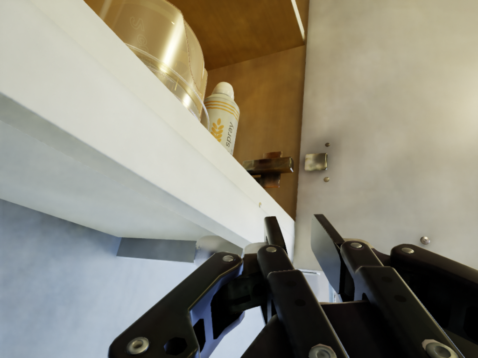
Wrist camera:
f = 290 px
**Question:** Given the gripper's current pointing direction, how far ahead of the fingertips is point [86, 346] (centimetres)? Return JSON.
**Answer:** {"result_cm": 19.3}

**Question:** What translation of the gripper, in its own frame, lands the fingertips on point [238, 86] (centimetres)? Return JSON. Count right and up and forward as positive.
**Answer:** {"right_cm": -2.6, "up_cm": 9.8, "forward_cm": 34.4}

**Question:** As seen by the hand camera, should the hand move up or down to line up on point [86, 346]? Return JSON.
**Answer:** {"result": "down"}

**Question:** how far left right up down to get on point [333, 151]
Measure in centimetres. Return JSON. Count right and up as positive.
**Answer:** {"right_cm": 8.4, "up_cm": 1.7}

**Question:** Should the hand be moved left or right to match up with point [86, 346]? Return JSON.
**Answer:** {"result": "left"}

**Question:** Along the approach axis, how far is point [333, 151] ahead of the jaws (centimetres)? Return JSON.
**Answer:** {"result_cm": 18.7}

